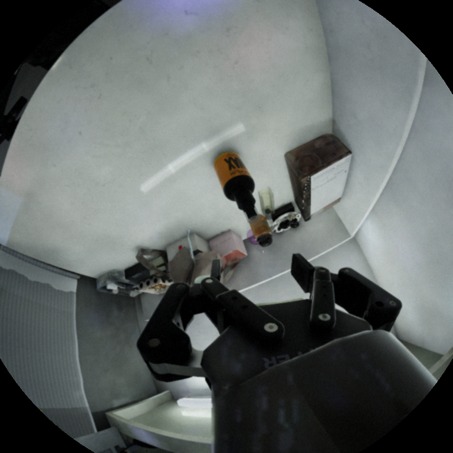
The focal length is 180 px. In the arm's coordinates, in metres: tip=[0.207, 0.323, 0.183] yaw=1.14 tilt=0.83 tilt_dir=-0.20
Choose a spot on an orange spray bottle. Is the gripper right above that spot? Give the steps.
Orange spray bottle: at (226, 171)
Going straight down, the gripper lands at: (207, 146)
Offset right in the picture: about 0.016 m
Offset up in the picture: about -0.018 m
Picture right, in the arm's axes = (cos(yaw), sin(yaw)) = (cos(1.14), sin(1.14)) = (0.418, 0.909)
Picture up, in the arm's axes = (-sin(yaw), cos(yaw)) = (-0.909, 0.418)
Move = offset right * picture right + offset up * picture up = 0.016 * (0.418, 0.909) + (-0.018) * (-0.909, 0.418) = (0.023, 0.007) m
Goal = tip + move = (0.207, 0.323) + (0.023, 0.007) = (0.230, 0.330) m
Distance to move = sqrt(0.023^2 + 0.007^2) = 0.024 m
Lined up (within 0.02 m)? 0.024 >= 0.02, so no
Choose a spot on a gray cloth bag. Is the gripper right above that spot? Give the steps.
Gray cloth bag: at (180, 269)
Going straight down, the gripper lands at: (207, 146)
Offset right in the picture: about -0.111 m
Offset up in the picture: about -0.231 m
Picture right, in the arm's axes = (cos(yaw), sin(yaw)) = (cos(1.14), sin(1.14)) = (0.418, 0.909)
Picture up, in the arm's axes = (-sin(yaw), cos(yaw)) = (-0.909, 0.418)
Move = offset right * picture right + offset up * picture up = -0.111 * (0.418, 0.909) + (-0.231) * (-0.909, 0.418) = (0.164, -0.197) m
Goal = tip + move = (0.207, 0.323) + (0.164, -0.197) = (0.371, 0.126) m
Distance to move = sqrt(0.164^2 + (-0.197)^2) = 0.256 m
Lined up (within 0.02 m)? 0.256 >= 0.02, so no
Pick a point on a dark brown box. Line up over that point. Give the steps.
Dark brown box: at (314, 158)
Going straight down, the gripper lands at: (207, 146)
Offset right in the picture: about 0.184 m
Offset up in the picture: about -0.020 m
Picture right, in the arm's axes = (cos(yaw), sin(yaw)) = (cos(1.14), sin(1.14)) = (0.418, 0.909)
Picture up, in the arm's axes = (-sin(yaw), cos(yaw)) = (-0.909, 0.418)
Move = offset right * picture right + offset up * picture up = 0.184 * (0.418, 0.909) + (-0.020) * (-0.909, 0.418) = (0.095, 0.159) m
Goal = tip + move = (0.207, 0.323) + (0.095, 0.159) = (0.302, 0.482) m
Distance to move = sqrt(0.095^2 + 0.159^2) = 0.185 m
Lined up already (within 0.02 m)? 0.185 >= 0.02, so no
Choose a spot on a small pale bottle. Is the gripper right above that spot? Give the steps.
Small pale bottle: at (269, 203)
Going straight down, the gripper lands at: (207, 146)
Offset right in the picture: about 0.128 m
Offset up in the picture: about -0.163 m
Picture right, in the arm's axes = (cos(yaw), sin(yaw)) = (cos(1.14), sin(1.14)) = (0.418, 0.909)
Picture up, in the arm's axes = (-sin(yaw), cos(yaw)) = (-0.909, 0.418)
Move = offset right * picture right + offset up * picture up = 0.128 * (0.418, 0.909) + (-0.163) * (-0.909, 0.418) = (0.202, 0.048) m
Goal = tip + move = (0.207, 0.323) + (0.202, 0.048) = (0.409, 0.371) m
Distance to move = sqrt(0.202^2 + 0.048^2) = 0.208 m
Lined up (within 0.02 m)? 0.208 >= 0.02, so no
